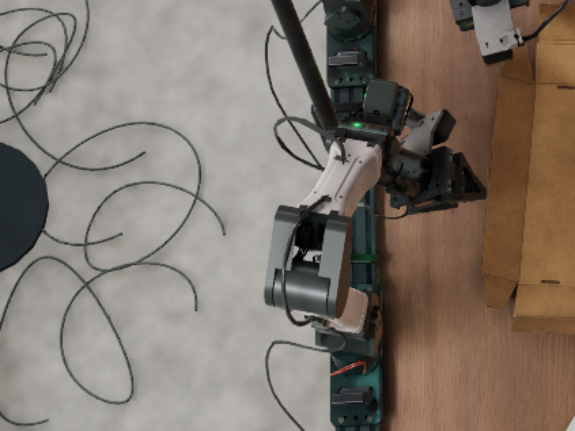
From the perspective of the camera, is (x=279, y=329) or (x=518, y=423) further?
(x=279, y=329)

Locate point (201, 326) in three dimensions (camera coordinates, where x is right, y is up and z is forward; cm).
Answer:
(-14.6, -19.0, 428.3)

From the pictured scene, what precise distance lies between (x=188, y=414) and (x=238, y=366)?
0.117 m

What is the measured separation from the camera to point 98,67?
14.791 feet

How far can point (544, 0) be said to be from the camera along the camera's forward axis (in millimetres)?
3579

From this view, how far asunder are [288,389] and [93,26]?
79.5 cm

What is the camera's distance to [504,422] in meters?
3.352

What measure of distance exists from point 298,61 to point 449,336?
0.499 meters

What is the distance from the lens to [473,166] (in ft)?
11.485

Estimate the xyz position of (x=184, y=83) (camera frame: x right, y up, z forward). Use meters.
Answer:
(-0.183, 0.234, 4.466)

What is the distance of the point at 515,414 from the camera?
11.003 feet

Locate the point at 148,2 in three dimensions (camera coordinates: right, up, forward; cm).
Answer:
(-25.0, 38.5, 454.1)

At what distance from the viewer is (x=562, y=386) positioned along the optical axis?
3357mm

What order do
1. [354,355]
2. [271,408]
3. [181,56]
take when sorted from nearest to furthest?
[354,355]
[271,408]
[181,56]

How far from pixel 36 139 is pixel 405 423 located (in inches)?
52.04

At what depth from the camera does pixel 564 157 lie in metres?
3.479

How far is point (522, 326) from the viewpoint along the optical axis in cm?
333.5

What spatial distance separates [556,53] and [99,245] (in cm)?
113.9

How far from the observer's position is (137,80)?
176.54 inches

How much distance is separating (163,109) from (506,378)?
1.262m

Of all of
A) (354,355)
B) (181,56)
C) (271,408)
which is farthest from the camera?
(181,56)

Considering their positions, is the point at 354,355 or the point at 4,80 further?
the point at 4,80
